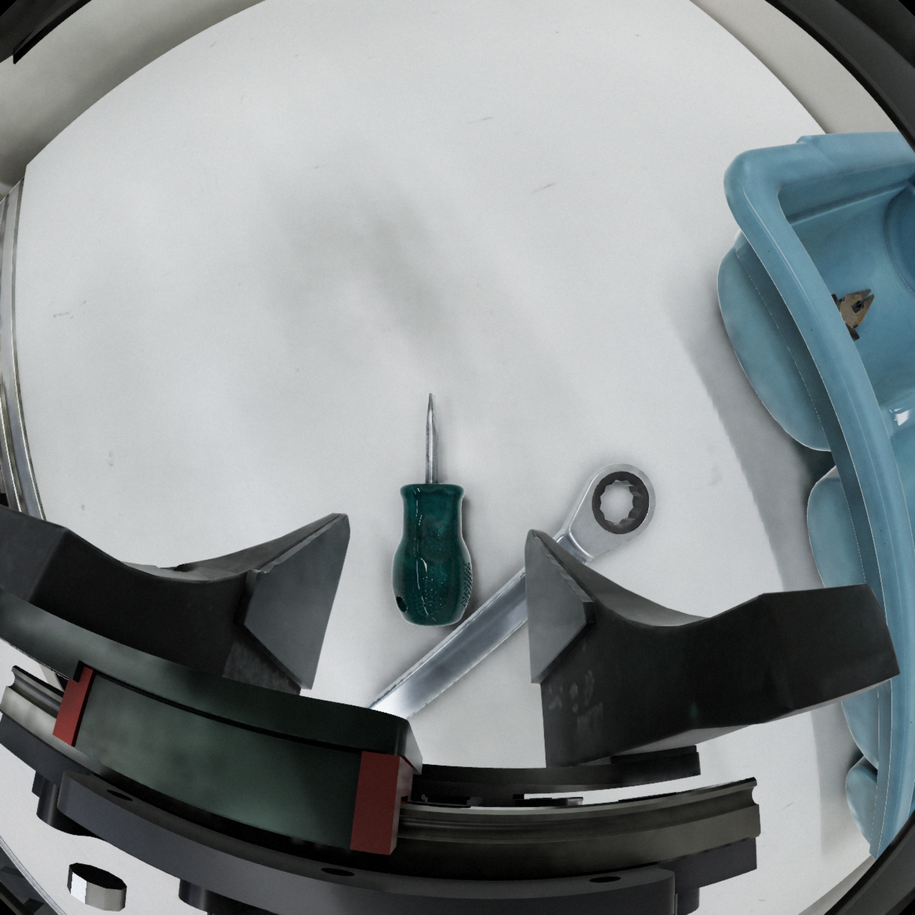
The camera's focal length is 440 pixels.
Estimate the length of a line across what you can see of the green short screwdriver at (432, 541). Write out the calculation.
Real size ~ 9.8 cm
Endpoints: (432, 394), (432, 626)
Apparent size = 626 - 394 = 232 px
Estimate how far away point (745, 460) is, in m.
0.20
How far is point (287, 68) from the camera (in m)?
0.22
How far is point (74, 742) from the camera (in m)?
0.02
